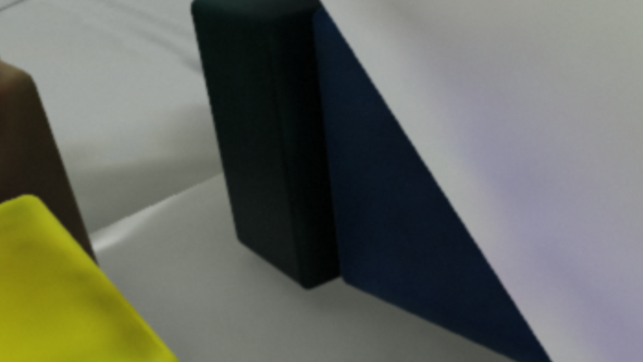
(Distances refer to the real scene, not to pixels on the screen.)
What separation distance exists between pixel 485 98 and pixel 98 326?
0.04 m

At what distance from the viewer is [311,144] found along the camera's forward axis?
0.408 ft

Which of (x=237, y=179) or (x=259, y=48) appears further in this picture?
(x=237, y=179)

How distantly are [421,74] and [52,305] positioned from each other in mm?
47

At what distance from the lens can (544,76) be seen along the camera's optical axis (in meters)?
0.04

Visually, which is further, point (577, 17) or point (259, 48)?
point (259, 48)

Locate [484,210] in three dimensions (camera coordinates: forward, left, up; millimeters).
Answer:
(42, -9, -2)

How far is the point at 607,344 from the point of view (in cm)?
3.7

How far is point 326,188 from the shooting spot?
130mm

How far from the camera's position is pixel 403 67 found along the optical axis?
1.88 inches

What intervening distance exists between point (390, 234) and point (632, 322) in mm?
86

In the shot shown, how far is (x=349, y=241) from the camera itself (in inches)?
5.16

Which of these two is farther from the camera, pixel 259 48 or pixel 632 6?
pixel 259 48

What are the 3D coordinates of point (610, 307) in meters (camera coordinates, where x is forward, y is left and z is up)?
(0.038, -0.015, -0.006)

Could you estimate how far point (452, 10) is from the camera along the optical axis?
0.05m

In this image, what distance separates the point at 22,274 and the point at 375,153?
5.7 cm

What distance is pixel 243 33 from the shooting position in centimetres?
11.8
